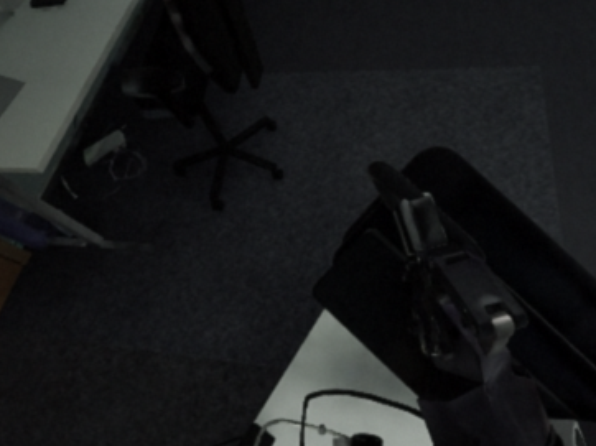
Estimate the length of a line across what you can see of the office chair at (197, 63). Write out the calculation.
Physical size ≈ 49.3 cm
Edges: (121, 89), (256, 44)
Size in pixels = √((256 − 121)² + (89 − 44)²) = 142 px
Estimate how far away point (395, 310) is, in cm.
30.5
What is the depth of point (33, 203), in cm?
140.2
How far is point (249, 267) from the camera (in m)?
1.61
